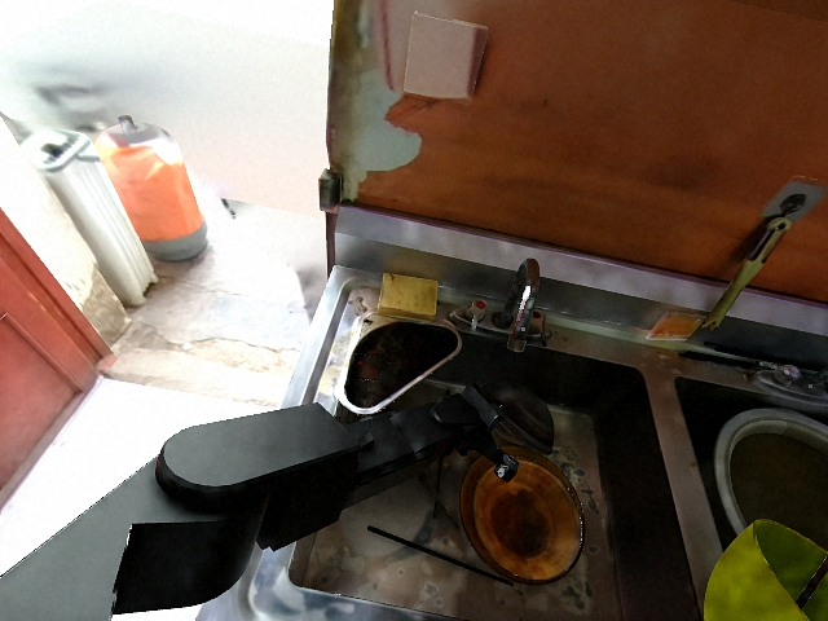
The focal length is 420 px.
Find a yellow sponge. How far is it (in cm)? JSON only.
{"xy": [415, 303], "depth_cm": 70.9}
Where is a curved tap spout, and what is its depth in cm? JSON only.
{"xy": [524, 272], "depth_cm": 60.4}
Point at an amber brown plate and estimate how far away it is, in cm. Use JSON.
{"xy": [518, 531], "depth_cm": 66.6}
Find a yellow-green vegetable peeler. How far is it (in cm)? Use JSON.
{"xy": [736, 287], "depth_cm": 65.6}
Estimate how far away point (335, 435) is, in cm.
40.3
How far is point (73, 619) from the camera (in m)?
0.215
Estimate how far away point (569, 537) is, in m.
0.643
